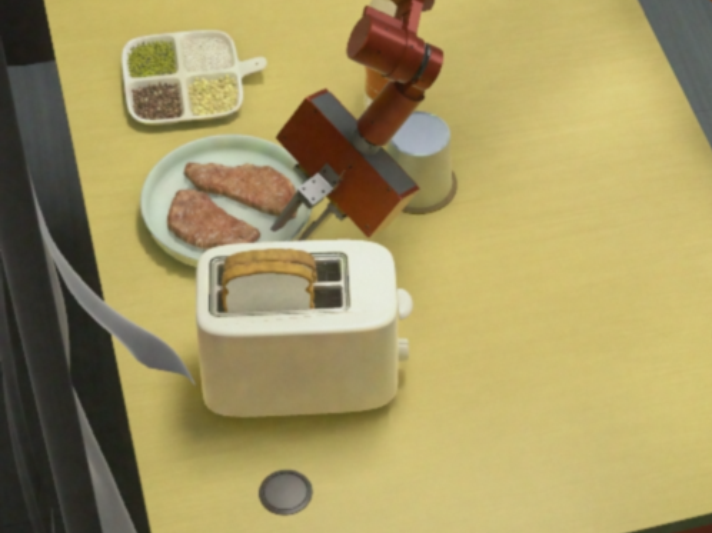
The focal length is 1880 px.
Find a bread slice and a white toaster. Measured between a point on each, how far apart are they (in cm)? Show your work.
Bread slice: at (265, 287), depth ≈ 201.3 cm
White toaster: at (245, 379), depth ≈ 206.1 cm
Difference in the image plane ≈ 10.6 cm
Depth difference = 206.1 - 201.3 = 4.8 cm
Distance = sqrt(difference in the image plane^2 + depth difference^2) = sqrt(10.6^2 + 4.8^2) = 11.6 cm
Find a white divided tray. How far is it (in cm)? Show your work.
Position in the image: (139, 82)
Edge pixels: (124, 83), (265, 68)
Size in the image = sqrt((265 - 124)^2 + (83 - 68)^2) = 142 px
True size ≈ 18.2 cm
Distance = focal length * true size / size in the image = 1880 * 18.2 / 142 = 241.0 cm
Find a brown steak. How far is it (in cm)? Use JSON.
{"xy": [259, 186], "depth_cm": 233.2}
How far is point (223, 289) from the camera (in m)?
2.02
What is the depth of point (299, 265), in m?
2.01
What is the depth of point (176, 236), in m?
2.28
